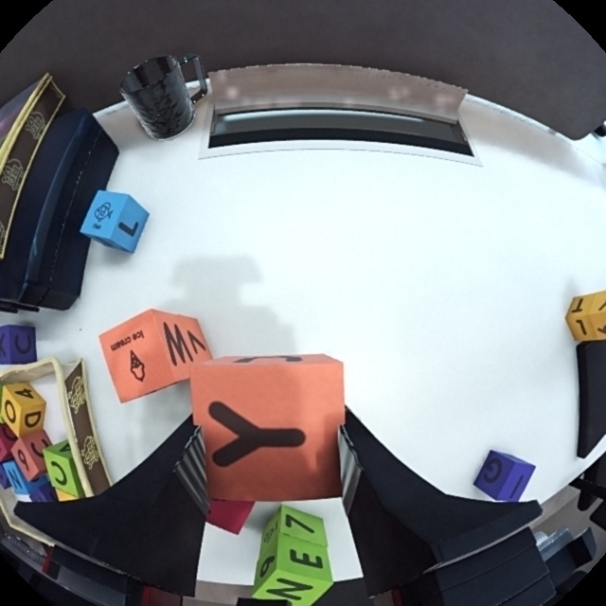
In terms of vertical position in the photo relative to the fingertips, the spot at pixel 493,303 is further up.
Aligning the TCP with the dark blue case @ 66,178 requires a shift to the left.
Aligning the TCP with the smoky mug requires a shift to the left.
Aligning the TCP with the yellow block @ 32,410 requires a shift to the left.
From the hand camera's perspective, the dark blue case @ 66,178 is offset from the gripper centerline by 0.12 m up.
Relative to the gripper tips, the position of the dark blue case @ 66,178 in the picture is higher.
